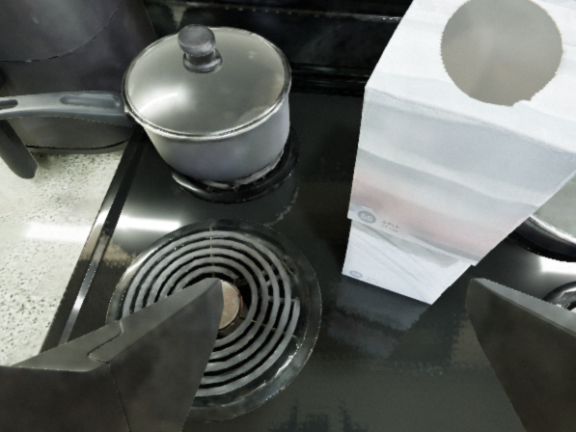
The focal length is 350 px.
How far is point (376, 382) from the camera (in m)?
0.361
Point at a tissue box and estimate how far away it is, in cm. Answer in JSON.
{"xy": [454, 187], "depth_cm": 20.6}
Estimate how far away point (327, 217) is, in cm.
44.6
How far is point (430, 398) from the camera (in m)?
0.355
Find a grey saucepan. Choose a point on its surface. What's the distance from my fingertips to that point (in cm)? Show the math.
Where the fingertips would meet: at (345, 294), depth ≈ 11.0 cm
Grey saucepan: at (186, 160), depth ≈ 40.6 cm
Forward = object depth − fingertip depth = 40.6 − 11.0 = 29.6 cm
Right of the fingertips ≈ -16.8 cm
Down from the fingertips ≈ -12.9 cm
Total distance = √(forward² + right² + down²) = √(29.6² + (-16.8)² + (-12.9)²) = 36.4 cm
